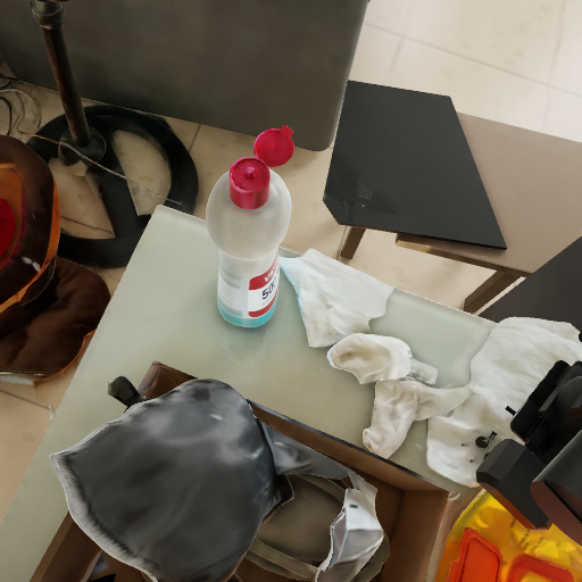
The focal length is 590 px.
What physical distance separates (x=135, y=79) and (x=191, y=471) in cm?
127.1

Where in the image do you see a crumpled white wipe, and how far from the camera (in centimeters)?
(381, 354), 56.0 centimeters

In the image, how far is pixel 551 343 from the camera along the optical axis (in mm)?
598

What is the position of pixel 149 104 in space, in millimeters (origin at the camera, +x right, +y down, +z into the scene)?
(-367, -485, 1539)

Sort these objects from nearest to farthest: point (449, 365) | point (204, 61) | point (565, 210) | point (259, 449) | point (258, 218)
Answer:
point (258, 218) < point (259, 449) < point (449, 365) < point (565, 210) < point (204, 61)

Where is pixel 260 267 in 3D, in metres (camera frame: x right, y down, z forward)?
(-0.023, -0.018, 0.453)

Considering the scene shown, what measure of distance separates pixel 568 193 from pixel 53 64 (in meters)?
0.986

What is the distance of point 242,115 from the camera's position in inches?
58.82

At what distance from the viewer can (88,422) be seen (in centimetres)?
54.4

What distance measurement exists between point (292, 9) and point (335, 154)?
12.13 inches

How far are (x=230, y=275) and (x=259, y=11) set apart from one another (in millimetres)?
876

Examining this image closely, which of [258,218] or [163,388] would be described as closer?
[258,218]

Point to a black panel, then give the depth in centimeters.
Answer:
(401,156), 108.7 centimeters

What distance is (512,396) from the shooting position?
1.894ft

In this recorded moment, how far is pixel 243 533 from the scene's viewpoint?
410mm

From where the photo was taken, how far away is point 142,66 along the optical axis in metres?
1.405

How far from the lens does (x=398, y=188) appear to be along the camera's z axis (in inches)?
41.91

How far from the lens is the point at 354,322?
59.2cm

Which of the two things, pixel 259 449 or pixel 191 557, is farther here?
pixel 259 449

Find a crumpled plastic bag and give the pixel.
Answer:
(352,535)

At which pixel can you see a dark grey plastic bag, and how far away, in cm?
[194, 508], 39.8 cm
